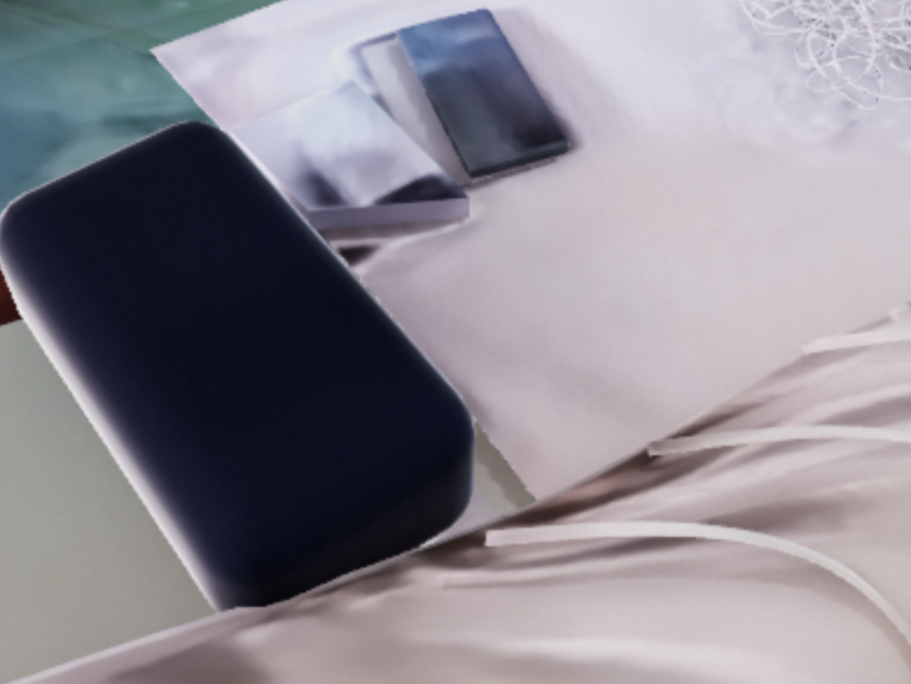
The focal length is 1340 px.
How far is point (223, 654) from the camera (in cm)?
60.5
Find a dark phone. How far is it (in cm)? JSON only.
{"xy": [470, 113], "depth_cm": 90.7}
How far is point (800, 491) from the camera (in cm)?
63.5
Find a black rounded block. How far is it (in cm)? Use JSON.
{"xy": [143, 250], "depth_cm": 71.4}
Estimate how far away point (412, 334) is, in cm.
80.4
